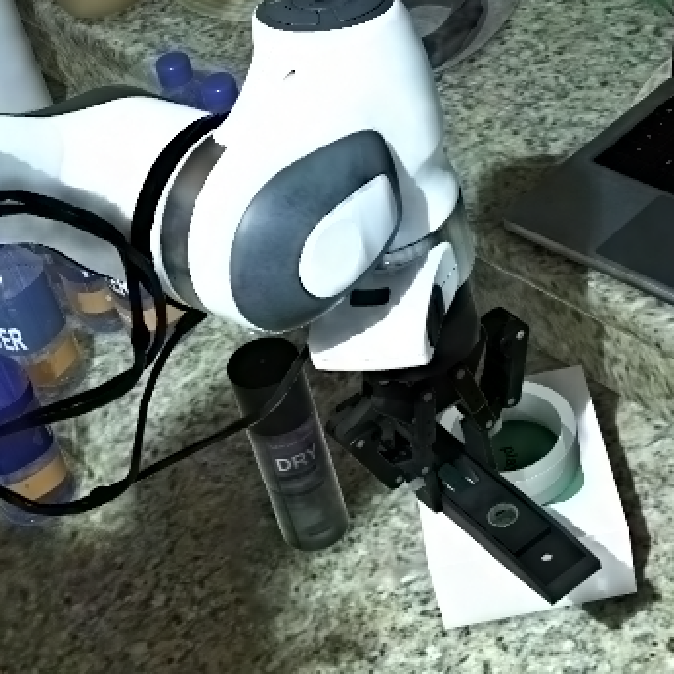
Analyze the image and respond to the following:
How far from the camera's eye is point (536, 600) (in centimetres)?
109.7

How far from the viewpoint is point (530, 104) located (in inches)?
53.25

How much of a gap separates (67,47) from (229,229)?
3.376 ft

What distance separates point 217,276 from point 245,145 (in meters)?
0.063

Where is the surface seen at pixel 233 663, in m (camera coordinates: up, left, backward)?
(-0.228, 0.072, -1.130)

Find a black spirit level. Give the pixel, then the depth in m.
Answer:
[522, 538], 0.951 m

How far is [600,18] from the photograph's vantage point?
143.0 centimetres

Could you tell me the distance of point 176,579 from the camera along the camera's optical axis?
1199 mm

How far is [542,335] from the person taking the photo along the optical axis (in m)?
1.283

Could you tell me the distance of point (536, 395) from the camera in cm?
112.2

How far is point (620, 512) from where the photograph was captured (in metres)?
1.066

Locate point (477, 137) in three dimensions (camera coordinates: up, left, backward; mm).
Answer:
(167, -118, -1332)

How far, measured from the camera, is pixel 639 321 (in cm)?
114.4

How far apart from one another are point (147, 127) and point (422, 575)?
1.587 ft

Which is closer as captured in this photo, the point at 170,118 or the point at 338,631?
the point at 170,118

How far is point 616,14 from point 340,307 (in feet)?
2.305
